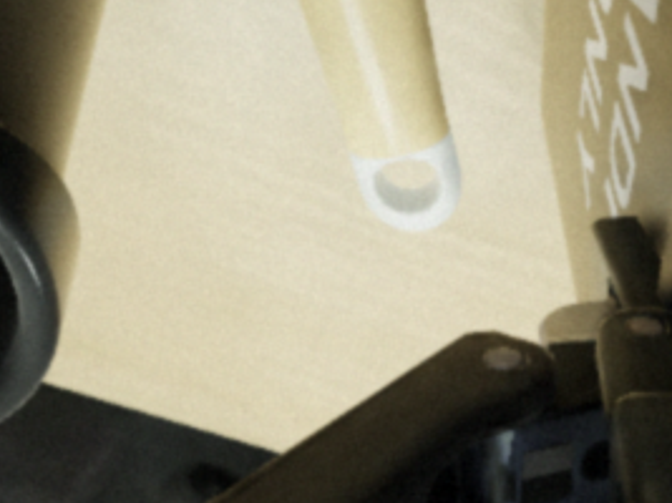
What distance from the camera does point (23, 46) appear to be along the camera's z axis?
0.15 meters

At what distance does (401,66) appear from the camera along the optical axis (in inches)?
7.79

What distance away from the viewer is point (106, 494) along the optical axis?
1852 mm

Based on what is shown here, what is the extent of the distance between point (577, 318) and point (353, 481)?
5.0 cm

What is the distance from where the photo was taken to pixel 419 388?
4.43 inches

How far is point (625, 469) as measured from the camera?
0.09m

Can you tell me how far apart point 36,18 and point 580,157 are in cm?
11.4

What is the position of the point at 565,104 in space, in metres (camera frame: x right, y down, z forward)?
(0.053, -0.034, 0.233)

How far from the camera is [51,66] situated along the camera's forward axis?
0.15 m

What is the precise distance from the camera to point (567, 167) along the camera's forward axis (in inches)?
9.25

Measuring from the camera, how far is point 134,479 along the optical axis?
181.9 centimetres

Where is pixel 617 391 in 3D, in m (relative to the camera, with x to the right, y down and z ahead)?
(0.030, 0.015, 0.109)

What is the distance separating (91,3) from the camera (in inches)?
7.00

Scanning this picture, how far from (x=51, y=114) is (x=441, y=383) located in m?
0.07

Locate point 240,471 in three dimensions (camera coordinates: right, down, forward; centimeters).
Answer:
(-16.2, 37.8, 180.6)
